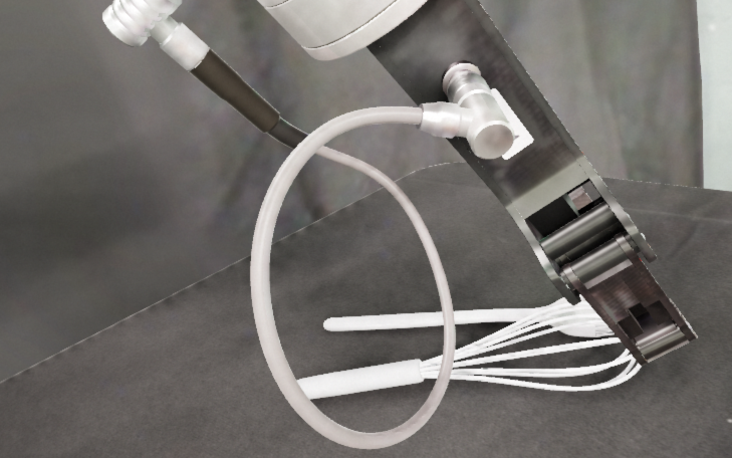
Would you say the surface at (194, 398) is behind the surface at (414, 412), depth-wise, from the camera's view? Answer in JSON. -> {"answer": true}
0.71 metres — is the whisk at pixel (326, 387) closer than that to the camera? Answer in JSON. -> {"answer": true}
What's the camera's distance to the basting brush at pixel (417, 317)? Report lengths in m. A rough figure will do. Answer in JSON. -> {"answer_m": 0.37}
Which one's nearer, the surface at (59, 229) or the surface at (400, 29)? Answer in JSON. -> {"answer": "surface at (400, 29)"}
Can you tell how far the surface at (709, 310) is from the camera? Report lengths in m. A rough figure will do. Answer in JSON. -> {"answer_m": 0.32}
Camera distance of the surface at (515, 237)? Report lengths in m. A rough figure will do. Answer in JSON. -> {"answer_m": 0.46}
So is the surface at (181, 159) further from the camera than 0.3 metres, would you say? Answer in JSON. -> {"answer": true}
